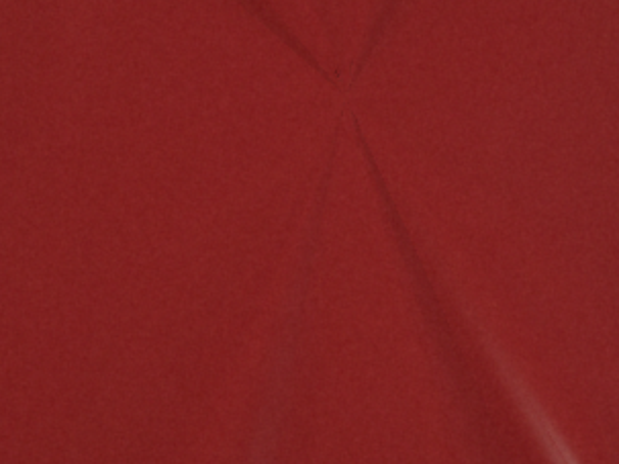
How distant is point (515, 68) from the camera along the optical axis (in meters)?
0.07

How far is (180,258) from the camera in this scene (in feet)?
0.21

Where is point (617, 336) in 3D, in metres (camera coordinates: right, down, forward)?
(0.013, 0.005, 0.061)

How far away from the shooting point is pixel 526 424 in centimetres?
5.9

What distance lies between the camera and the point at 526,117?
0.232ft

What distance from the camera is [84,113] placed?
7.5 cm

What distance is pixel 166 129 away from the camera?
2.82 inches

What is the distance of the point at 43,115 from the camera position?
0.08 meters

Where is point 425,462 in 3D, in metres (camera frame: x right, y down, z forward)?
(0.005, 0.009, 0.057)

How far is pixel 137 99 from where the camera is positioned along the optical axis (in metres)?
0.07

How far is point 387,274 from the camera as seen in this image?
6.4 centimetres

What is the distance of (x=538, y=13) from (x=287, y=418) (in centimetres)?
2.9

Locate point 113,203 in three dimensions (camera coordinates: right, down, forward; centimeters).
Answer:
(-0.9, -0.1, 6.9)
